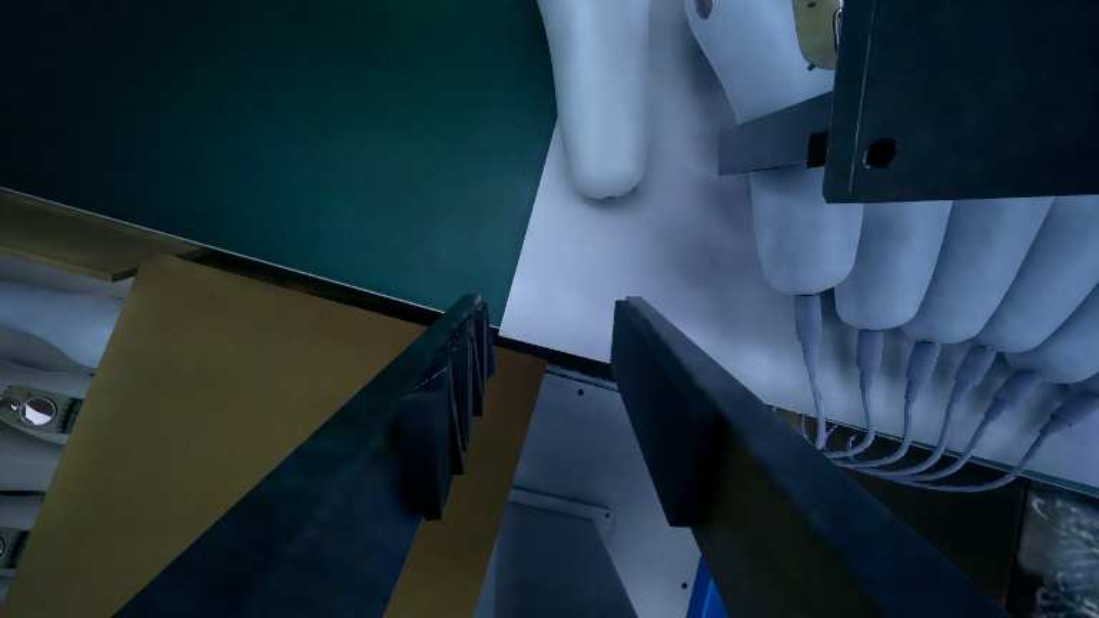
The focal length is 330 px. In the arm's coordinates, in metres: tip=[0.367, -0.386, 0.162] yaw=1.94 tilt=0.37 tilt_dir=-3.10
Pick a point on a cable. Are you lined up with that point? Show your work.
Cable: pixel (906, 438)
Spot straight below the gripper: (526, 326)
Offset right in the image: about 0.235 m
Offset up in the image: about -0.066 m
Image right, in the arm's axes = (cos(yaw), sin(yaw)) = (cos(1.94), sin(1.94)) = (-0.361, 0.933)
Image up, in the arm's axes = (-sin(yaw), cos(yaw)) = (-0.933, -0.361)
Move = offset right * image right + offset up * image up = 0.235 * (-0.361, 0.933) + (-0.066) * (-0.933, -0.361) = (-0.023, 0.243) m
New position = tip + move = (0.367, -0.386) + (-0.023, 0.243) = (0.344, -0.143) m
Length of the move = sqrt((-0.023)^2 + 0.243^2) = 0.244 m
Lined up (within 0.02 m)? 0.244 >= 0.02, so no
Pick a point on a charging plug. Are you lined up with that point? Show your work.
Charging plug: pixel (803, 305)
Spot straight below the gripper: (526, 326)
Offset right in the image: about 0.135 m
Offset up in the image: about 0.013 m
Image right, in the arm's axes = (cos(yaw), sin(yaw)) = (cos(1.94), sin(1.94)) = (-0.361, 0.933)
Image up, in the arm's axes = (-sin(yaw), cos(yaw)) = (-0.933, -0.361)
Move = offset right * image right + offset up * image up = 0.135 * (-0.361, 0.933) + 0.013 * (-0.933, -0.361) = (-0.061, 0.121) m
New position = tip + move = (0.367, -0.386) + (-0.061, 0.121) = (0.306, -0.265) m
Length of the move = sqrt((-0.061)^2 + 0.121^2) = 0.136 m
Lined up (within 0.02 m)? 0.136 >= 0.02, so no
